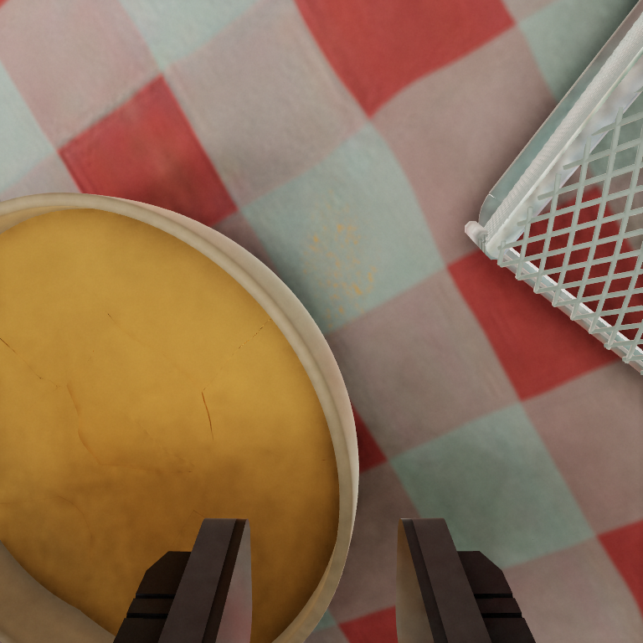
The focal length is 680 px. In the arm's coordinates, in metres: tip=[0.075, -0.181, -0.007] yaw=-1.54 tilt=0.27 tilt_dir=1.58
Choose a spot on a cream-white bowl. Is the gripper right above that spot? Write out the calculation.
Cream-white bowl: pixel (314, 351)
Spot straight below the gripper: (408, 404)
Gap right in the image ≈ -0.011 m
Gap up in the image ≈ 0.029 m
Image right, in the arm's axes = (cos(yaw), sin(yaw)) = (cos(-1.54), sin(-1.54)) = (0.031, -1.000)
Image up, in the arm's axes = (-sin(yaw), cos(yaw)) = (1.000, 0.031)
Move = gap right · image right + gap up · image up = -0.011 · (0.031, -1.000) + 0.029 · (1.000, 0.031) = (0.029, 0.012) m
Target = tip + move = (0.075, -0.181) + (0.029, 0.012) = (0.104, -0.169) m
Distance to move = √(0.029² + 0.012²) = 0.031 m
Lined up (within 0.02 m)? 0.031 ≥ 0.02, so no
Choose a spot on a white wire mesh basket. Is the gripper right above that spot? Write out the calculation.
White wire mesh basket: pixel (516, 192)
Spot straight below the gripper: (408, 404)
Gap right in the image ≈ 0.025 m
Gap up in the image ≈ 0.058 m
Image right, in the arm's axes = (cos(yaw), sin(yaw)) = (cos(-1.54), sin(-1.54)) = (0.031, -1.000)
Image up, in the arm's axes = (-sin(yaw), cos(yaw)) = (1.000, 0.031)
Move = gap right · image right + gap up · image up = 0.025 · (0.031, -1.000) + 0.058 · (1.000, 0.031) = (0.059, -0.023) m
Target = tip + move = (0.075, -0.181) + (0.059, -0.023) = (0.134, -0.204) m
Distance to move = √(0.059² + (-0.023)²) = 0.063 m
Lined up (within 0.02 m)? 0.063 ≥ 0.02, so no
